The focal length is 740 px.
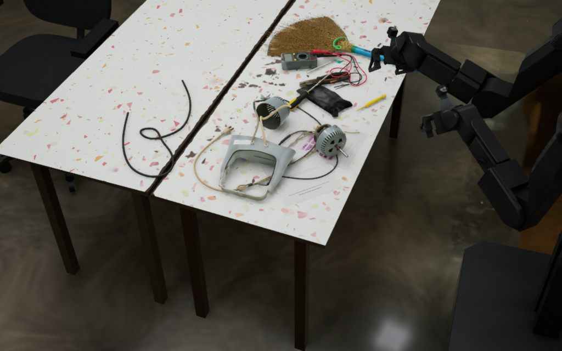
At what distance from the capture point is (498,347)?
2444mm

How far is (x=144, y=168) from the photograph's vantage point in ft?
7.85

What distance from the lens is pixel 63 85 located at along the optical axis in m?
2.73

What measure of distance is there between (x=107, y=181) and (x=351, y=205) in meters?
1.27

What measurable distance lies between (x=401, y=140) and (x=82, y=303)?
166.9cm

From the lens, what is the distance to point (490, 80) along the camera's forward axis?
2.23 m

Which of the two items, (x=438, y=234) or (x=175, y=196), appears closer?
(x=175, y=196)

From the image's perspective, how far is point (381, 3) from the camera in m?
3.11

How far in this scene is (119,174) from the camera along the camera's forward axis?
7.779ft

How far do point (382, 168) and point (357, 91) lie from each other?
2.761ft

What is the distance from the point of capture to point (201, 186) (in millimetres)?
2327

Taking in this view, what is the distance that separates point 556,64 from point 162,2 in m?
1.73

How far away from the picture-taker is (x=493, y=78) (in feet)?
7.34

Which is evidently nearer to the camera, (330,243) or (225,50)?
(225,50)

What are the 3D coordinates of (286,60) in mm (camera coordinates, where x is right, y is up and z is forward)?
(21, 428, 2750)

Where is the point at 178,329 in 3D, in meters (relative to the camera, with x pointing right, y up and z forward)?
(-0.389, -0.585, 2.809)

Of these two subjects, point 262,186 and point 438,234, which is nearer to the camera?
point 262,186
